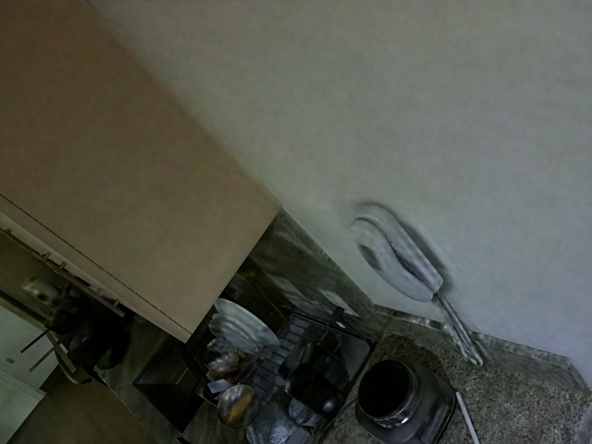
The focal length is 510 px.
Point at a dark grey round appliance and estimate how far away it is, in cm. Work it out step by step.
Location: (399, 402)
Edge pixels: (359, 383), (446, 427)
Span in the image = √((446 - 359)² + (427 - 383)²) = 97 px
Real span ≈ 18.7 cm
Distance = focal length × real span / span in the image = 510 × 18.7 / 97 = 98.3 cm
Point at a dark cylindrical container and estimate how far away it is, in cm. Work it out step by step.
Location: (328, 405)
Edge pixels: (304, 405), (325, 377)
Span in the image = √((325 - 304)² + (405 - 377)²) = 35 px
Real span ≈ 8.2 cm
Distance = focal length × real span / span in the image = 510 × 8.2 / 35 = 119.5 cm
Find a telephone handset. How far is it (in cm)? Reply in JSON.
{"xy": [361, 239], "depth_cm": 77.7}
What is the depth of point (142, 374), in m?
2.130
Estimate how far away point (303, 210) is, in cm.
98.0
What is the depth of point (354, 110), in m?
0.617
